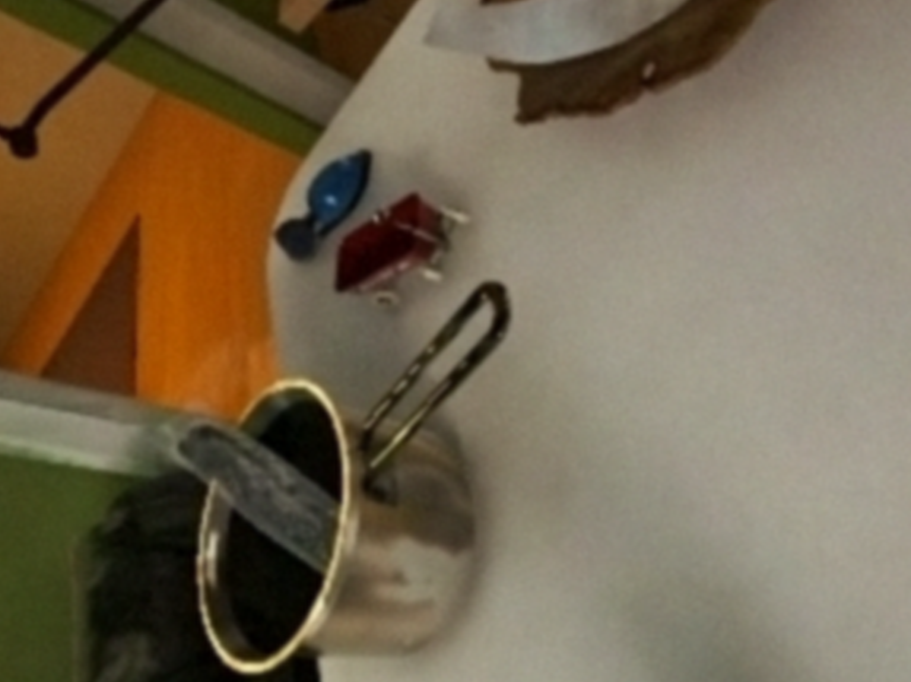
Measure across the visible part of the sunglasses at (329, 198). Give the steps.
Actual span ≈ 12.1 cm
Edges: (285, 252), (368, 151)
Span in pixels = sqrt((368 - 285)^2 + (252 - 151)^2) = 131 px
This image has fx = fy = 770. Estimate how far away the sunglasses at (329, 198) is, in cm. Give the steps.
Depth = focal length * actual span / span in pixels = 770 * 12.1 / 131 = 71.1 cm
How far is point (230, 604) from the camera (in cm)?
48.4
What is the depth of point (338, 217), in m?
0.68
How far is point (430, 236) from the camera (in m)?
0.51
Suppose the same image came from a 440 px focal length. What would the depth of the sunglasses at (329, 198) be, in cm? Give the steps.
Depth = focal length * actual span / span in pixels = 440 * 12.1 / 131 = 40.6 cm
